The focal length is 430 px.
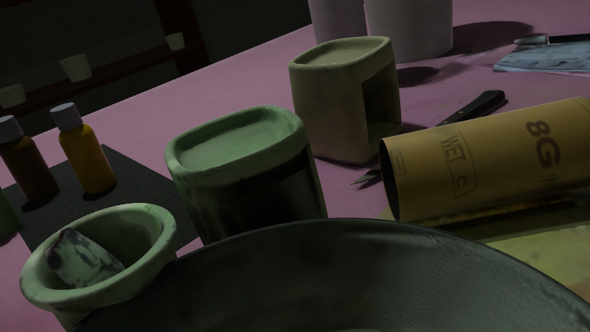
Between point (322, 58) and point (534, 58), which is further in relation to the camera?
point (534, 58)

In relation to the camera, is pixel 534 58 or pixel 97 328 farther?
pixel 534 58

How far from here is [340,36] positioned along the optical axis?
53.7cm

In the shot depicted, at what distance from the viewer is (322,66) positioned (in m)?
0.370

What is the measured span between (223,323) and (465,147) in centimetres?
17.9

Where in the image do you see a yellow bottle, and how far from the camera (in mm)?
(85, 160), 454 mm

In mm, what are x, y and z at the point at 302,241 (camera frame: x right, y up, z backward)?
(4, -40, -230)

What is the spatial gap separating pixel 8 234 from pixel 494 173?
43.9 centimetres

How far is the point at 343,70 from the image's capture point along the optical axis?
363 millimetres

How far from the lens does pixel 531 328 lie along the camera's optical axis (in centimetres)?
17.1

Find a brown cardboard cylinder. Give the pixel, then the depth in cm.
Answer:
[545, 157], 26.5 cm

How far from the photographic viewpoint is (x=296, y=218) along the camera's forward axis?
0.320 metres

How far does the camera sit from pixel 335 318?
0.786 feet

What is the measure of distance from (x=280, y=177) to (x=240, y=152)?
0.037m

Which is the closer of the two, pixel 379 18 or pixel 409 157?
pixel 409 157

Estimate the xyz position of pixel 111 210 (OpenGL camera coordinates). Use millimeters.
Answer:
(-111, -27, -262)

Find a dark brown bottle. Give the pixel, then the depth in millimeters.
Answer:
(27, 179), 468 millimeters

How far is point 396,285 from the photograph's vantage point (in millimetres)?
220

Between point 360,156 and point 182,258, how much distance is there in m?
0.219

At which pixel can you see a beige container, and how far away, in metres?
(330,109), 0.388 metres

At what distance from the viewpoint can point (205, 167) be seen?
262 mm
